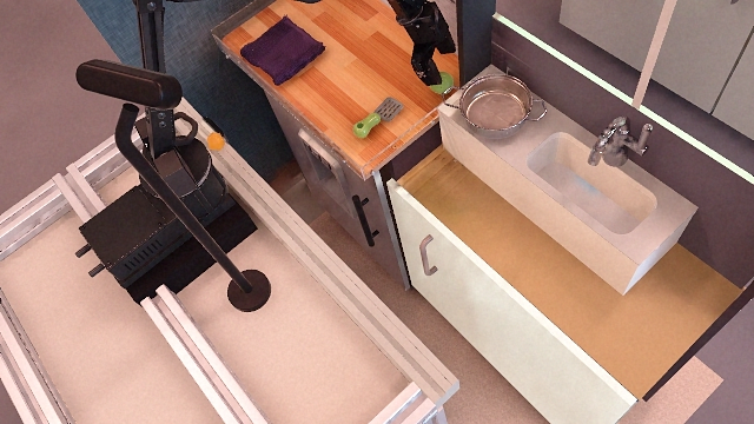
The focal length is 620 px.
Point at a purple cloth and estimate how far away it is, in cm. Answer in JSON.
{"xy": [284, 53], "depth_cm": 99.5}
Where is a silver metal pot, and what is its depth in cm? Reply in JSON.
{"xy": [495, 104], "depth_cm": 87.1}
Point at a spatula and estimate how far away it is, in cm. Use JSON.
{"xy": [362, 125], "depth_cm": 89.5}
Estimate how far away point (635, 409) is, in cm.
114.8
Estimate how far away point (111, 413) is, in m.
0.808
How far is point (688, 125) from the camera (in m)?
1.428
